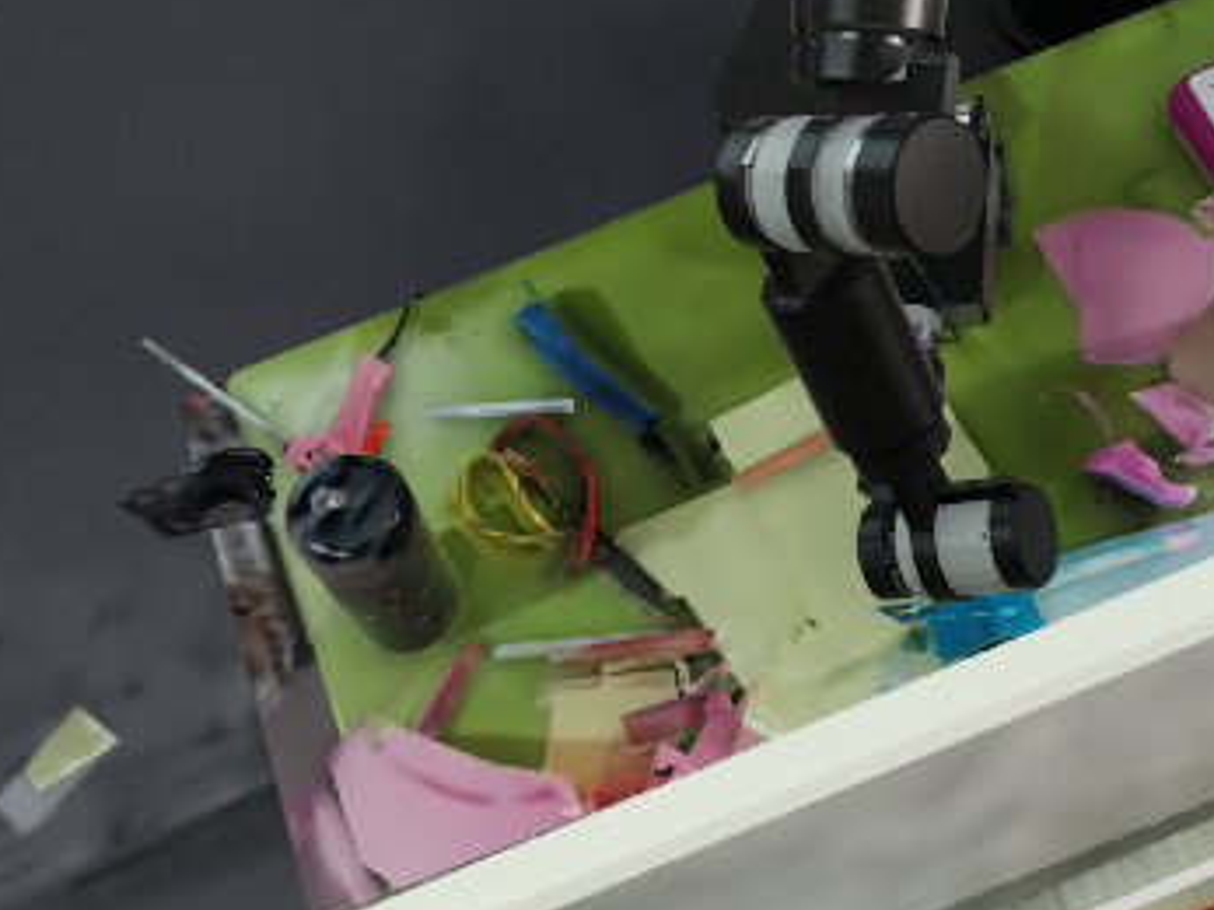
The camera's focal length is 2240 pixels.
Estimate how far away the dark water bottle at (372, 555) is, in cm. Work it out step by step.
True size ≈ 7.8 cm
Opposite edges: (329, 592), (422, 514)
Size in pixels = √((422 - 329)² + (592 - 514)²) = 121 px
Distance from the camera = focal length · true size / size in pixels = 2240 · 7.8 / 121 = 144.4 cm
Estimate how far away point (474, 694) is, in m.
1.533
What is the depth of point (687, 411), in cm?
159.8
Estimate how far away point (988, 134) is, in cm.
149.9
